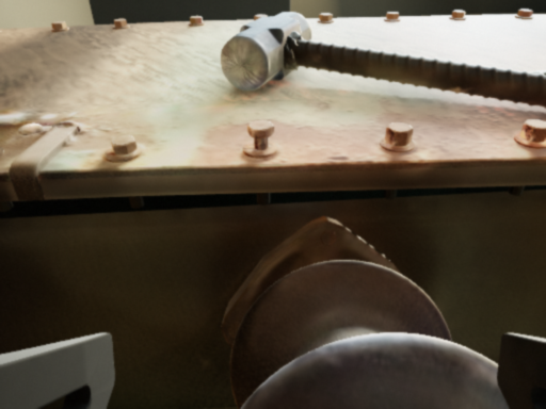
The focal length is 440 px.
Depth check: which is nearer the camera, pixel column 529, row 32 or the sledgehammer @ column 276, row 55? That would be the sledgehammer @ column 276, row 55.
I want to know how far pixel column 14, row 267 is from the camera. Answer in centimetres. I'd estimate 35.0 centimetres.
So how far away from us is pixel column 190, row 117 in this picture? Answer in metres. Close to 0.345 metres.
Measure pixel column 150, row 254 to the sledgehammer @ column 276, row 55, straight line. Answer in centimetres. Close to 19.7 centimetres.
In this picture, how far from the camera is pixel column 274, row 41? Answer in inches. Looks like 15.1 inches.
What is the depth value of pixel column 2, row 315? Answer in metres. The depth is 0.358 metres.
